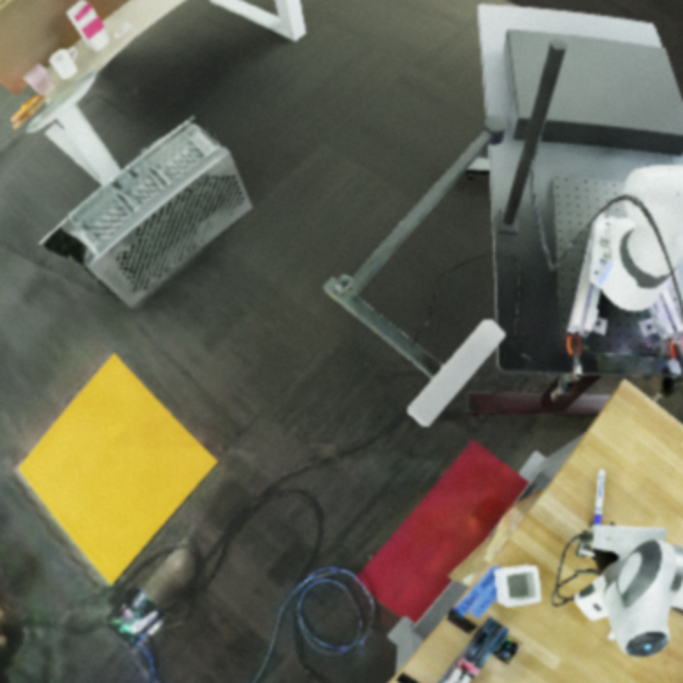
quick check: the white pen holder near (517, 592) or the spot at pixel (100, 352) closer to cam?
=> The white pen holder near (517, 592).
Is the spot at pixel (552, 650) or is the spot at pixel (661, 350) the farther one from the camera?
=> The spot at pixel (661, 350).
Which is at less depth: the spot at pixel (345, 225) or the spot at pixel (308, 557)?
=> The spot at pixel (308, 557).
